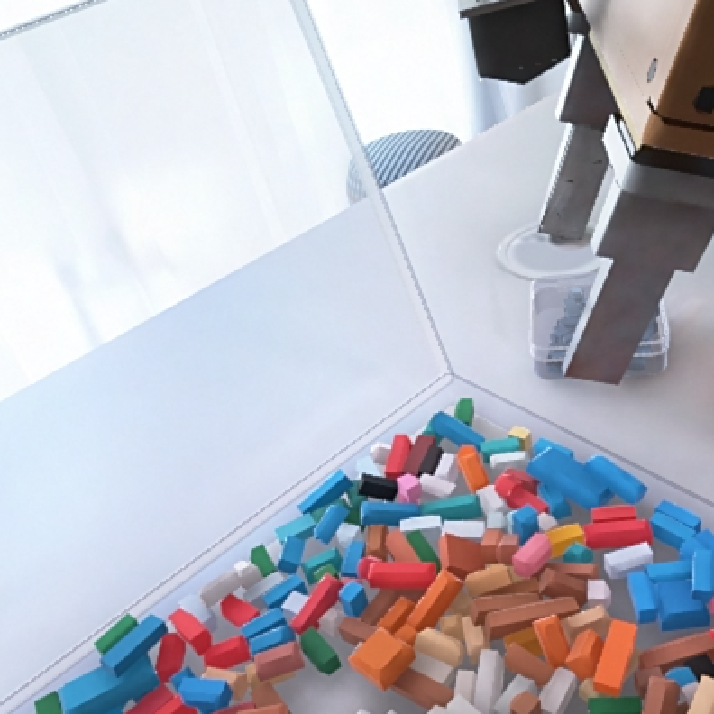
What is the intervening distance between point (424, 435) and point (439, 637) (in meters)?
0.10

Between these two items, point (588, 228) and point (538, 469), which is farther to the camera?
point (588, 228)

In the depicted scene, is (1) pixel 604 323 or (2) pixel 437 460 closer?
(1) pixel 604 323

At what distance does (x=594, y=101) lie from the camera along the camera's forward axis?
0.883 ft

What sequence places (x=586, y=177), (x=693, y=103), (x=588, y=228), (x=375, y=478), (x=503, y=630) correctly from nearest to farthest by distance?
1. (x=693, y=103)
2. (x=503, y=630)
3. (x=586, y=177)
4. (x=375, y=478)
5. (x=588, y=228)

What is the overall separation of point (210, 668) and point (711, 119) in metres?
0.21

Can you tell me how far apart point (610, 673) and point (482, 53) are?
0.17 m

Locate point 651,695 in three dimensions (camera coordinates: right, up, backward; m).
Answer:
(0.079, -0.090, -0.216)

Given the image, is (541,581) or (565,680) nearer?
(565,680)

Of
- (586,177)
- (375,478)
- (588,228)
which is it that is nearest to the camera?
(586,177)

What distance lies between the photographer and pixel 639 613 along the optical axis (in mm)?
244

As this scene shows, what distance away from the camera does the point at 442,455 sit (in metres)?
0.32

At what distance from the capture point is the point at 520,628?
0.25 meters

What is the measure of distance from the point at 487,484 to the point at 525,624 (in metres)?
0.06

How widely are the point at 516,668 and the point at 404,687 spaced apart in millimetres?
33

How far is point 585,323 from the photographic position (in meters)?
0.22

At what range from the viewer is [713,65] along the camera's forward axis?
147 millimetres

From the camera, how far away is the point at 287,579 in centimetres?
28.1

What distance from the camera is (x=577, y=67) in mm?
263

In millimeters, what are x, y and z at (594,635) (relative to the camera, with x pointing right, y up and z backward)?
(69, -81, -237)

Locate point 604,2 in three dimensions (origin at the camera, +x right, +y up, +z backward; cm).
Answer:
(5.9, 8.3, -20.2)

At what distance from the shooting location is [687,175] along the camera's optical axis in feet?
0.56

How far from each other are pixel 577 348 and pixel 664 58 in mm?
90
